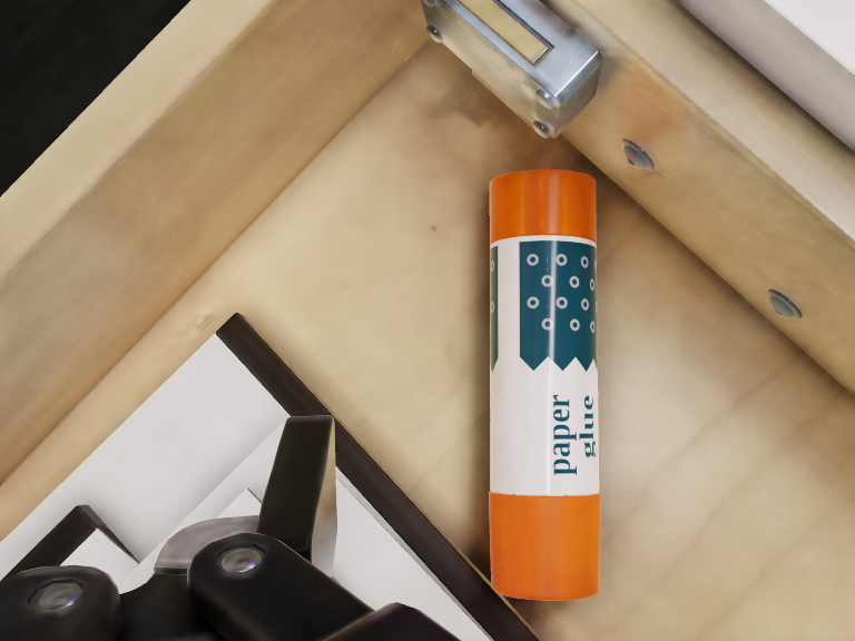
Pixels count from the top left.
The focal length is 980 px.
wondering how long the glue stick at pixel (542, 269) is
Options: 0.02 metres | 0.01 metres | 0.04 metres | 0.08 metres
0.08 metres
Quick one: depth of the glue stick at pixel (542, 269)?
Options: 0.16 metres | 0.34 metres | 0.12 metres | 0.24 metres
0.24 metres
